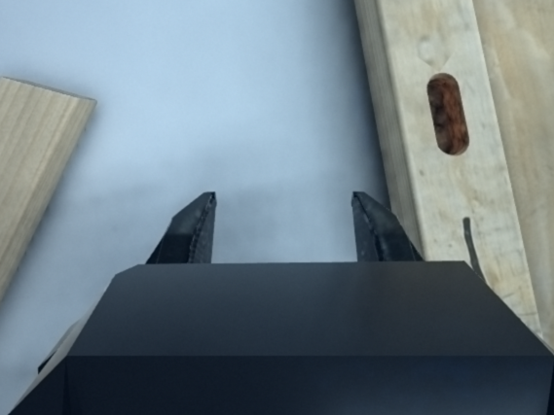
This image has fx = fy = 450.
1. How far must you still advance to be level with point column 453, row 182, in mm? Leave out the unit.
13
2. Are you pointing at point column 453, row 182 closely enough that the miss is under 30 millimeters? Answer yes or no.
No
